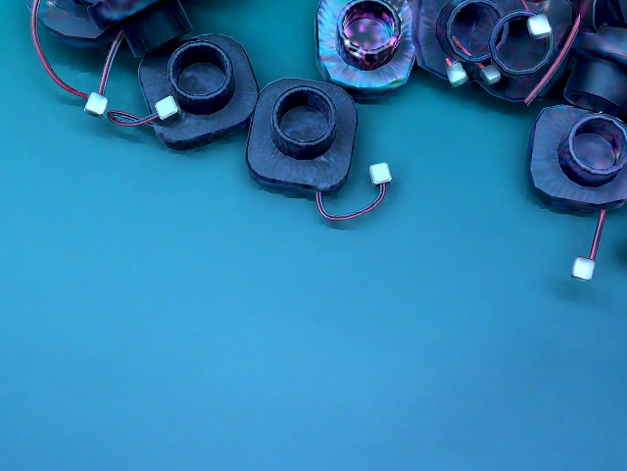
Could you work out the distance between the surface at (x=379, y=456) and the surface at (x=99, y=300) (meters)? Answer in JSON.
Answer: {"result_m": 0.070}
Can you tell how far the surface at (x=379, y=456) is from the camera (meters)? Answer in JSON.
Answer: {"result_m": 0.248}
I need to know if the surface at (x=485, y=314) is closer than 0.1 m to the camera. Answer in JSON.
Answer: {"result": false}
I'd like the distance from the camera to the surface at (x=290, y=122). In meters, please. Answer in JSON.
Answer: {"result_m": 0.260}
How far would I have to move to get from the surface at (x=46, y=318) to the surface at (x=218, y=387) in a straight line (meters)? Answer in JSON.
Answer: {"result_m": 0.041}
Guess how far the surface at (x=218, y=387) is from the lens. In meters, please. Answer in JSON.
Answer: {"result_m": 0.251}
